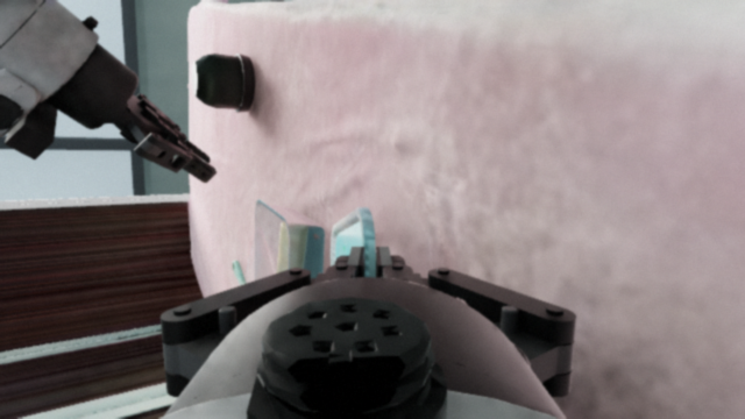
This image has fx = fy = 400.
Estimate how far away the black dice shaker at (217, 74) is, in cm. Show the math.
Physical size ≈ 7.3 cm
Endpoints: (217, 53), (217, 108)
Size in the image = 108 − 53 = 55 px
Distance = focal length × physical size ÷ size in the image = 400 × 7.3 ÷ 55 = 53.1 cm
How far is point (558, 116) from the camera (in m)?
0.182
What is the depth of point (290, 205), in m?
0.480
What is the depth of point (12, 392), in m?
0.884
